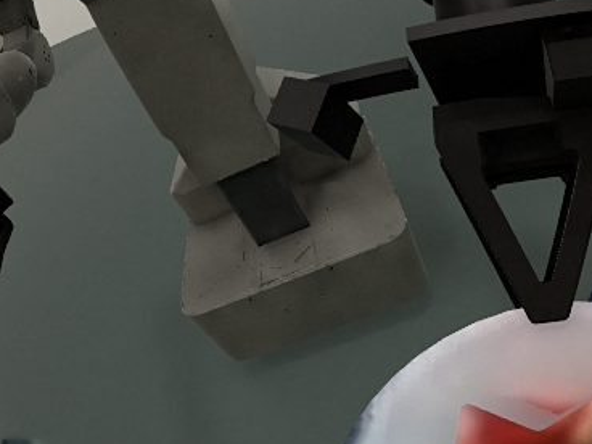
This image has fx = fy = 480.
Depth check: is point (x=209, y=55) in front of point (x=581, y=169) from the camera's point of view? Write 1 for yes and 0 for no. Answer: 0
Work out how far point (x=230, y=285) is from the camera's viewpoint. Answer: Approximately 38 inches
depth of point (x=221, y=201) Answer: Approximately 44 inches
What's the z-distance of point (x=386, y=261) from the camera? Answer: Approximately 35 inches
